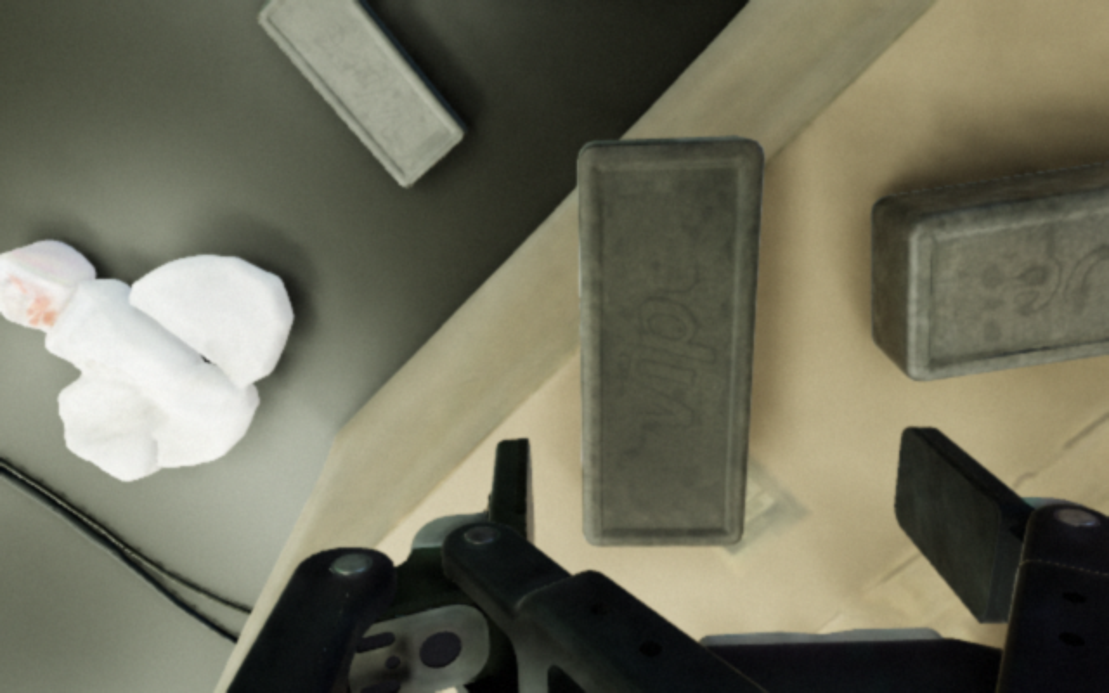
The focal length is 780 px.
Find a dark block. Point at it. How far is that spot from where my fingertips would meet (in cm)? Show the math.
Where the fingertips would meet: at (706, 455), depth ≈ 17.2 cm
Dark block: at (647, 401), depth ≈ 23.3 cm
Forward = object depth − fingertip depth = 23.3 − 17.2 = 6.1 cm
Right of the fingertips ≈ -0.6 cm
Down from the fingertips ≈ -0.8 cm
Distance = √(forward² + right² + down²) = √(6.1² + (-0.6)² + (-0.8)²) = 6.2 cm
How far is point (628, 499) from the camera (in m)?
0.243
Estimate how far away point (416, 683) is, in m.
0.112
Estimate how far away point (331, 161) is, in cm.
49.4
